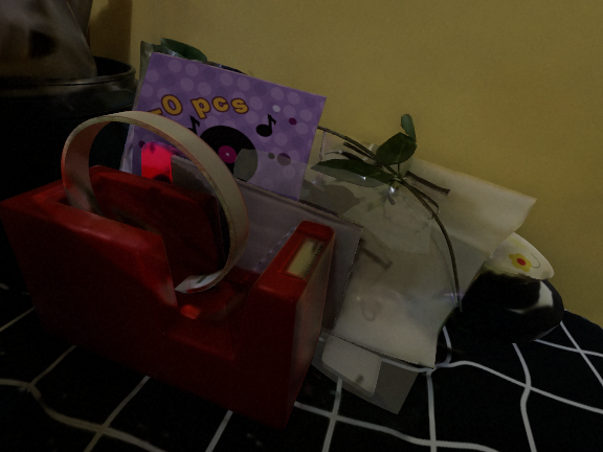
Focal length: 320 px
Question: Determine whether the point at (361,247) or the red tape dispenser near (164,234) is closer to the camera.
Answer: The red tape dispenser near (164,234)

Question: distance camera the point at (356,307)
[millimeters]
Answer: Roughly 175 mm

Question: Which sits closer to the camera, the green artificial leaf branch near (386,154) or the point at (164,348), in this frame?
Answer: The point at (164,348)

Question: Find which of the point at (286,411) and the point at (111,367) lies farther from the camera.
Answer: The point at (111,367)

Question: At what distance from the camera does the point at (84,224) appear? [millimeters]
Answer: Roughly 123 mm

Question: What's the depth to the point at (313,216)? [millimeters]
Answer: Roughly 144 mm

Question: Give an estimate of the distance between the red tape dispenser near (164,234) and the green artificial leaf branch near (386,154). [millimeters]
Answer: Roughly 130 mm

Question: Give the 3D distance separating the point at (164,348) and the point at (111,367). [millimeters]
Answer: Roughly 44 mm

